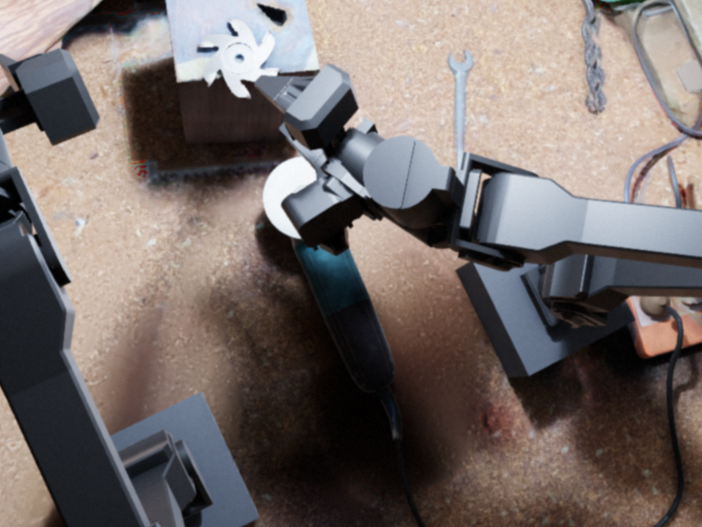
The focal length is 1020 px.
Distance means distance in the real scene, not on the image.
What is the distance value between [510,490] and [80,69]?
695mm

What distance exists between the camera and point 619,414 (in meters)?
1.204

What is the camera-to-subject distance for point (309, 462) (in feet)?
3.803

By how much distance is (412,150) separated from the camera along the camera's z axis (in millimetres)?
756

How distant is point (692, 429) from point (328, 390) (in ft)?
1.450

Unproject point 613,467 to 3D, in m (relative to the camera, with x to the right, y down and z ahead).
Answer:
(0.311, 0.241, 1.197)

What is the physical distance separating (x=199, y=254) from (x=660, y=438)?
0.588 metres

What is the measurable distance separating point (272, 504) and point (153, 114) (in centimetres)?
46.3

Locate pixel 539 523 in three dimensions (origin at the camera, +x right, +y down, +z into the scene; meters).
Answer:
(0.219, 0.302, 1.182)

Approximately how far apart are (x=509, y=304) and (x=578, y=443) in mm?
211

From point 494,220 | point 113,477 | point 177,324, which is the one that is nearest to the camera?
point 113,477

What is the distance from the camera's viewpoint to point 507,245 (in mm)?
793

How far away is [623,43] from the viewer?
4.174ft

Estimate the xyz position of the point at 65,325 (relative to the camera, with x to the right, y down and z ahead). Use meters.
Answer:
(-0.164, 0.035, 0.601)

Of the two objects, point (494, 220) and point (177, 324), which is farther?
point (177, 324)

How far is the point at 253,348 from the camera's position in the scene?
1.171 m

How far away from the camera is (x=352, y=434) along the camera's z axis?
117.0 cm

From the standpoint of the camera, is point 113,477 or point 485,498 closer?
point 113,477

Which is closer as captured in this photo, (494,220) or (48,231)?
(48,231)

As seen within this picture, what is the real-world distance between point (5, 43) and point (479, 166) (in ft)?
1.677

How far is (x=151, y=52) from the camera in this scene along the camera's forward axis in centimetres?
119.1

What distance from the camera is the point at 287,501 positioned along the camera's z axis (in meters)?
1.147

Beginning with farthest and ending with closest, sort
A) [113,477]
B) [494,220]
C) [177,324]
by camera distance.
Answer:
1. [177,324]
2. [494,220]
3. [113,477]
